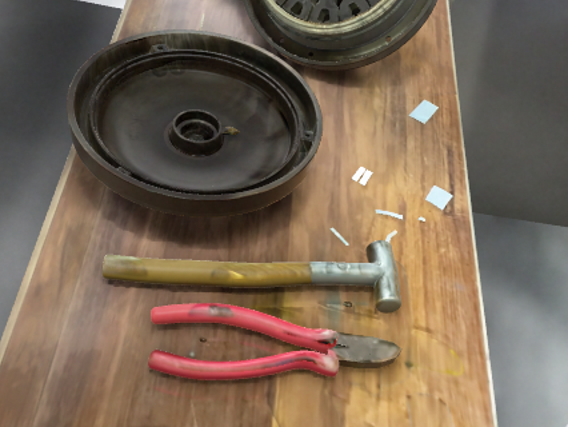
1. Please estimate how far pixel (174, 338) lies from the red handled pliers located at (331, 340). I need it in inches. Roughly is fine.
4
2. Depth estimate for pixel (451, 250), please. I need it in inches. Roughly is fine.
25
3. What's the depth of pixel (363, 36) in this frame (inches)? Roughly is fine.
28
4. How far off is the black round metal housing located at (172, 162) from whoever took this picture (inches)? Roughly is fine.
24
